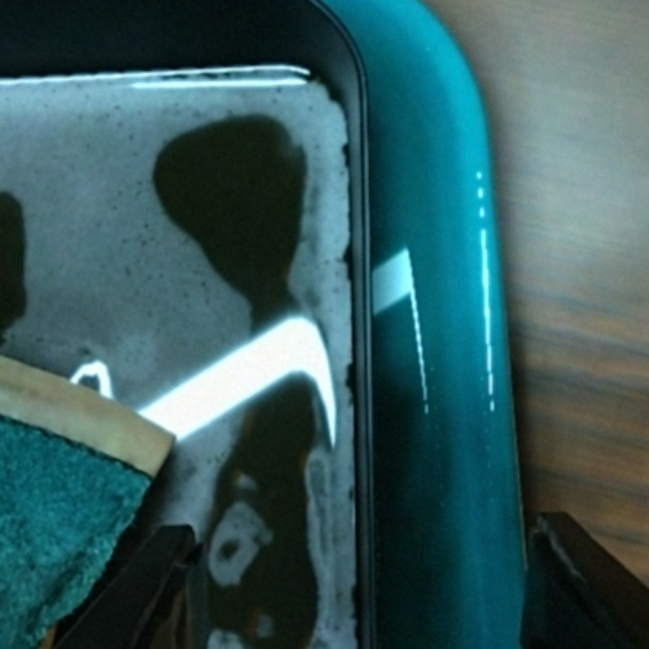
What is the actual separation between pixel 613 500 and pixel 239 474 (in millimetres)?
85

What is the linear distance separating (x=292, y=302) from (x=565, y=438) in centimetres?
7.0

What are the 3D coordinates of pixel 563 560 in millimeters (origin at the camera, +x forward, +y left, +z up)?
(81, -22, -21)

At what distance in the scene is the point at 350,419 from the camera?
0.660 ft

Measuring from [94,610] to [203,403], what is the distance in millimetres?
129

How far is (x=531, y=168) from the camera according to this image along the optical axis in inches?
8.11

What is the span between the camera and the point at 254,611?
206 mm

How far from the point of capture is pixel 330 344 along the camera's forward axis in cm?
20.3

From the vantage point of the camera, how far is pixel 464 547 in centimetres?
20.0

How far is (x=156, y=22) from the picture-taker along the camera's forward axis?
0.186 metres

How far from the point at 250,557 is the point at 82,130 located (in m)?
0.105

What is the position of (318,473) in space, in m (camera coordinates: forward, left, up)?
(0.204, 0.001, -0.033)

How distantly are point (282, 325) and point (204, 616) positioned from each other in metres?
0.111

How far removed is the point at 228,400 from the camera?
0.678 feet

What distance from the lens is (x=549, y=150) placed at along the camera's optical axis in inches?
8.09

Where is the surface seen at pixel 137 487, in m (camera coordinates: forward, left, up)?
(0.190, 0.038, -0.033)

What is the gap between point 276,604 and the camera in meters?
0.205

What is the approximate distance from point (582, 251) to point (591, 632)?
0.143m
